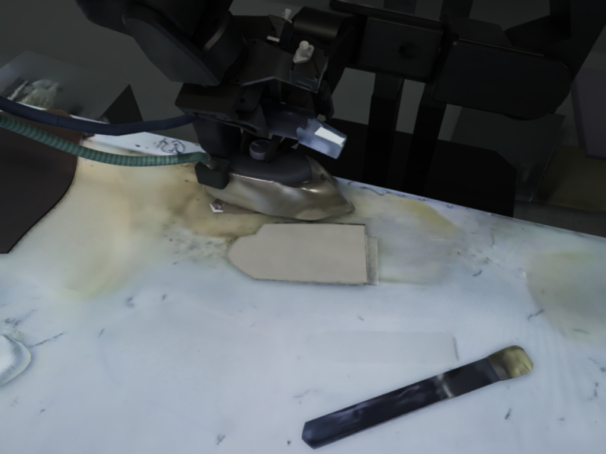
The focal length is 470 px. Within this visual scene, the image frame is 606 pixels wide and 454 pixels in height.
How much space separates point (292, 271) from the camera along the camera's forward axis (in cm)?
50.0

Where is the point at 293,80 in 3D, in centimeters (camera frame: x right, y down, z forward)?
(-0.8, -12.1, 38.6)

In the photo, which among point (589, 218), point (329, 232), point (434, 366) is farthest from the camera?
point (589, 218)

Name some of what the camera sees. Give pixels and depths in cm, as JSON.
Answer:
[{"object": "clothes iron", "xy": [313, 198], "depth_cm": 53.2}, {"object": "flat brown strip", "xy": [222, 206], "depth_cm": 56.3}, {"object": "long dark blade", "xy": [399, 404], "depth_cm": 41.4}, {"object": "beige cardboard template", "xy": [338, 256], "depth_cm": 51.1}]

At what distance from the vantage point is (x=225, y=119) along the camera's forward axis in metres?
0.414

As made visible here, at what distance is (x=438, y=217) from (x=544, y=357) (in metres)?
0.186

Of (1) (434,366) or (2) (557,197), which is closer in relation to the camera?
(1) (434,366)

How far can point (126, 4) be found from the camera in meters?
0.335

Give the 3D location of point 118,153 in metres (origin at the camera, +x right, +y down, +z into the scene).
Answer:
(-0.248, -0.099, 0.629)

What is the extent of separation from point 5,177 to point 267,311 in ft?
1.289

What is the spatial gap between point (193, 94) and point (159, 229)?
18.7 centimetres

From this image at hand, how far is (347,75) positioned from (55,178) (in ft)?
5.279

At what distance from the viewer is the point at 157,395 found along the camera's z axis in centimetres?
42.5

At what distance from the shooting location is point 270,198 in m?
0.536

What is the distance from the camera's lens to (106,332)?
46.5 centimetres

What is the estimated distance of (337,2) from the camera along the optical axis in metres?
0.594

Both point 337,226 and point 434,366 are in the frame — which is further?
point 337,226

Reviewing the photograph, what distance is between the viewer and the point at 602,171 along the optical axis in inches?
62.81
